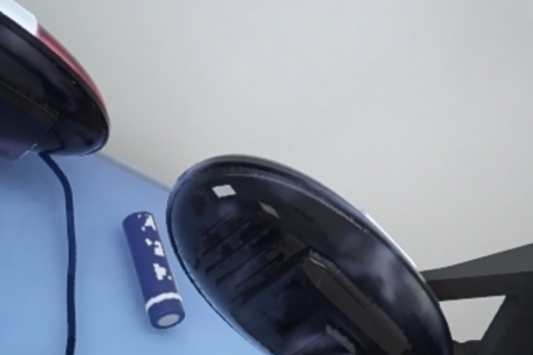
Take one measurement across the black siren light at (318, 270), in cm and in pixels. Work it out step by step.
Real span ≈ 5.0 cm
Edge pixels: (248, 341), (371, 218)
Span in the image = sqrt((371 - 248)^2 + (341 - 218)^2) = 174 px
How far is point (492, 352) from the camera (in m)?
0.24
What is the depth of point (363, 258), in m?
0.18
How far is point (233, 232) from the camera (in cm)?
16.7
